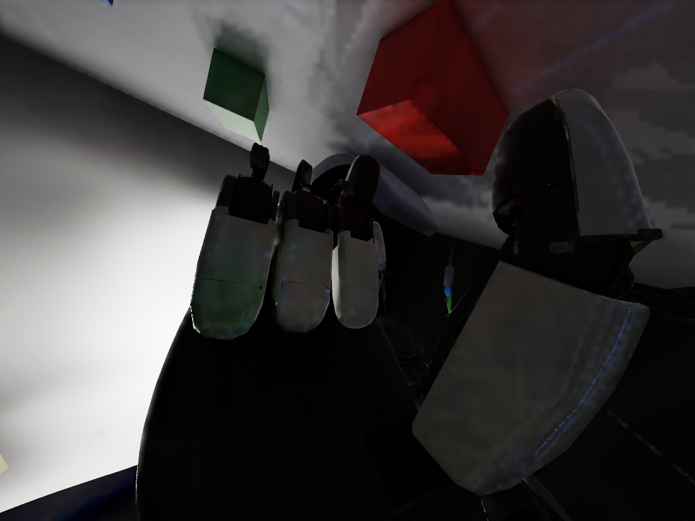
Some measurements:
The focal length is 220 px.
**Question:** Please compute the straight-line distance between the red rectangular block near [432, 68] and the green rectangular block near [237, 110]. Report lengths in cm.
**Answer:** 12.3

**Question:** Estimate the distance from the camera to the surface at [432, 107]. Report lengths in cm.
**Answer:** 7.4

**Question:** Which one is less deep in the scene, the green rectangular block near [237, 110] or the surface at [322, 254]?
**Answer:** surface at [322, 254]

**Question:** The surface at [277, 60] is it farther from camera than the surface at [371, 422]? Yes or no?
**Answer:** yes

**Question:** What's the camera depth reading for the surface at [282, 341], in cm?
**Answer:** 8.4

